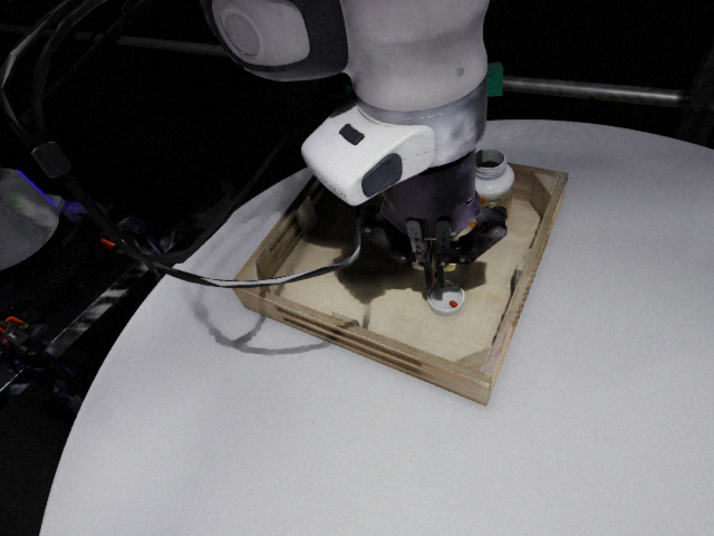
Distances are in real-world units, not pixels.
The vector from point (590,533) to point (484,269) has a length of 0.27 m.
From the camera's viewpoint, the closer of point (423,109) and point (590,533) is point (423,109).
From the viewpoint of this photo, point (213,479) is 0.44 m away.
